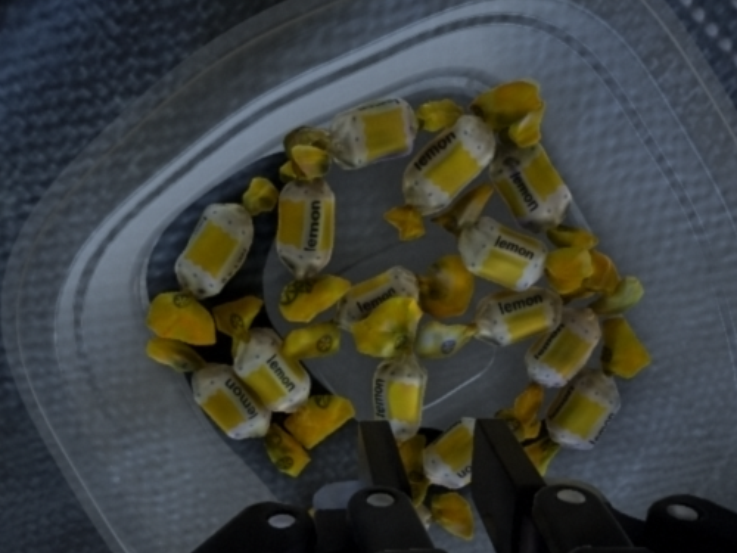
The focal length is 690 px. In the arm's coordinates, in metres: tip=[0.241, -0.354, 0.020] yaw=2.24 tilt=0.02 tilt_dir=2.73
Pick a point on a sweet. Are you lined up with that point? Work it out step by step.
Sweet: pixel (407, 400)
Spot straight below the gripper: (408, 406)
Error right in the image ≈ -0.001 m
Error up in the image ≈ 0.002 m
Image right, in the arm's axes = (cos(yaw), sin(yaw)) = (cos(2.24), sin(2.24)) = (-0.620, 0.784)
Image up, in the arm's axes = (-sin(yaw), cos(yaw)) = (-0.784, -0.620)
Move = error right · image right + error up · image up = -0.001 · (-0.620, 0.784) + 0.002 · (-0.784, -0.620) = (-0.001, -0.002) m
Goal = tip + move = (0.241, -0.354) + (-0.001, -0.002) = (0.240, -0.356) m
Distance to move = √((-0.001)² + (-0.002)²) = 0.002 m
Lined up (within 0.02 m)? 0.002 < 0.02, so yes
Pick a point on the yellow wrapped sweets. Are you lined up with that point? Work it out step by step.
Yellow wrapped sweets: pixel (392, 115)
Spot straight below the gripper: (408, 406)
Error right in the image ≈ -0.009 m
Error up in the image ≈ 0.079 m
Image right, in the arm's axes = (cos(yaw), sin(yaw)) = (cos(2.24), sin(2.24)) = (-0.620, 0.784)
Image up, in the arm's axes = (-sin(yaw), cos(yaw)) = (-0.784, -0.620)
Move = error right · image right + error up · image up = -0.009 · (-0.620, 0.784) + 0.079 · (-0.784, -0.620) = (-0.056, -0.056) m
Goal = tip + move = (0.241, -0.354) + (-0.056, -0.056) = (0.185, -0.410) m
Distance to move = √((-0.056)² + (-0.056)²) = 0.079 m
Lined up (within 0.02 m)? 0.079 ≥ 0.02, so no
